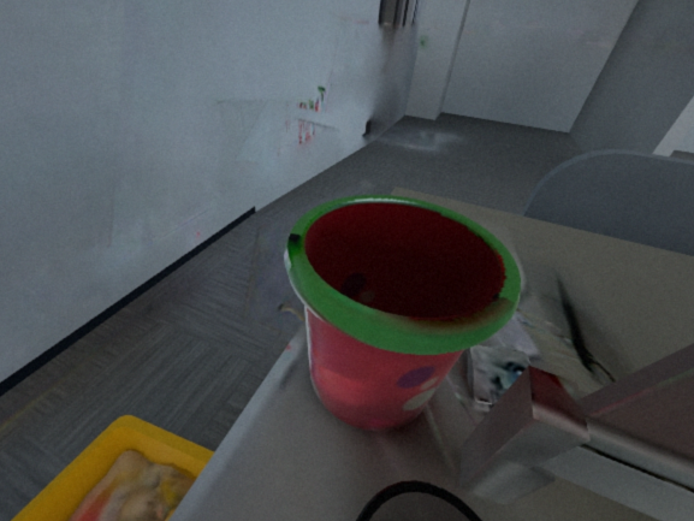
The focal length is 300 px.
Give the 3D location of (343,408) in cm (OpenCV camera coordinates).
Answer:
(-0.4, 14.3, 28.5)

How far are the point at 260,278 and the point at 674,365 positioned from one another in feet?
5.035

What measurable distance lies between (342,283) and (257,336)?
3.395 feet

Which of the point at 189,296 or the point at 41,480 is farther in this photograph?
the point at 189,296

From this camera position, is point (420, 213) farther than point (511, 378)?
No

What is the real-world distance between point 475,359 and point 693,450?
0.599 feet

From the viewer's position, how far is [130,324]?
4.123 ft

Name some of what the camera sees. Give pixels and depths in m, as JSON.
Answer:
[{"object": "yellow storage crate", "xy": [89, 467], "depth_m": 0.651}]

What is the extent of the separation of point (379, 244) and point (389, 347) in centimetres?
17.3

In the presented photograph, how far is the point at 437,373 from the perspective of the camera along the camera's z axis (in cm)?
23.8

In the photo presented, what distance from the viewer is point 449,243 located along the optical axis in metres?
0.304

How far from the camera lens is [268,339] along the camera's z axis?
1.261 metres

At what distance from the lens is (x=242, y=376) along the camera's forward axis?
112.1 centimetres

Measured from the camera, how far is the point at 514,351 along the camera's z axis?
35.9 cm

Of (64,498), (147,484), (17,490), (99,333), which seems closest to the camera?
(64,498)

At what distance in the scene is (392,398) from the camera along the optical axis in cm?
25.1

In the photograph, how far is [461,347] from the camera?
0.185 meters

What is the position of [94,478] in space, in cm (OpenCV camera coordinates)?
(-58.6, 50.6, 66.8)
